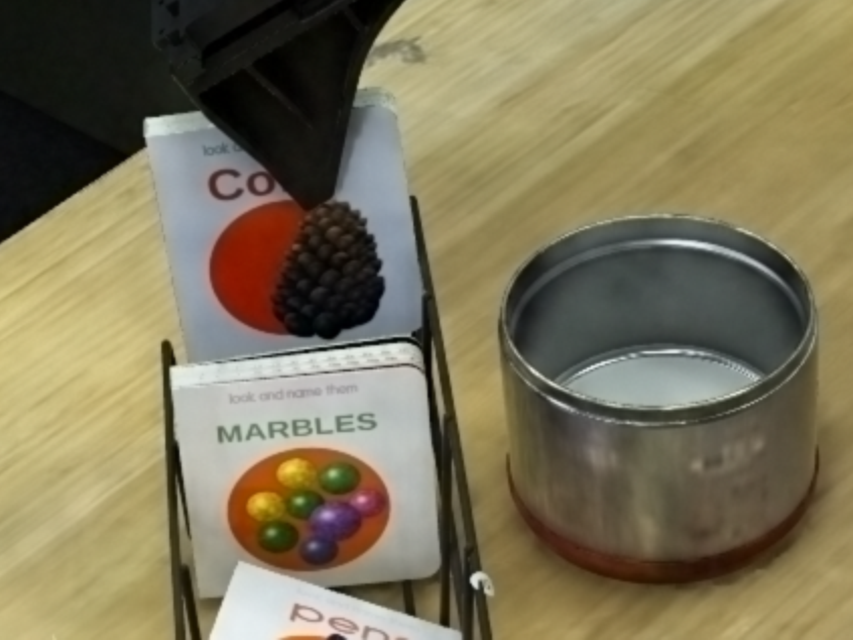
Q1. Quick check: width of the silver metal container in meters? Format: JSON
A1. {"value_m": 0.11}

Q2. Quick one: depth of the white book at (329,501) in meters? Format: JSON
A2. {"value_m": 1.23}

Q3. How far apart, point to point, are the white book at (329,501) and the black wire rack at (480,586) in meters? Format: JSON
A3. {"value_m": 0.15}

